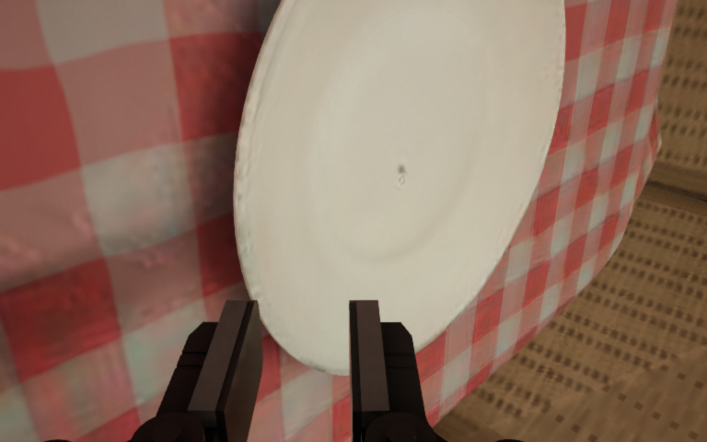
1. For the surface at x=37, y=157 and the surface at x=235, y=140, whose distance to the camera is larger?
The surface at x=235, y=140.
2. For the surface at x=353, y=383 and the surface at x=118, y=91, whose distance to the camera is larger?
The surface at x=118, y=91.
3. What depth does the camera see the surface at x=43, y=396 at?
0.185 m.
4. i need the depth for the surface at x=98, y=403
0.200 m.
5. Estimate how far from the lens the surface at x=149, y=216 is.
0.191 m.
